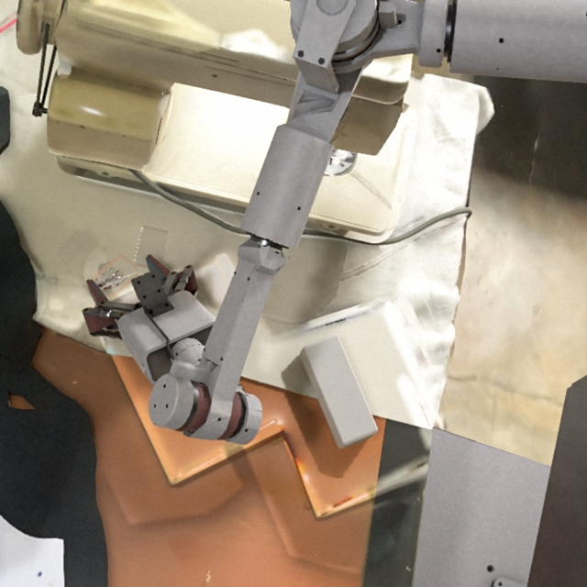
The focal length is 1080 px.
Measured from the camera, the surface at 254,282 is 0.926 meters away.
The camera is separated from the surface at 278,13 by 1.039 meters.
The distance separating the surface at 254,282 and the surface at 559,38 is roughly 0.316 meters.
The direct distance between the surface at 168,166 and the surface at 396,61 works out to 0.304 meters.
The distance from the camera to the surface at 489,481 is 1.684 meters.
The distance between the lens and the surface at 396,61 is 1.045 meters.
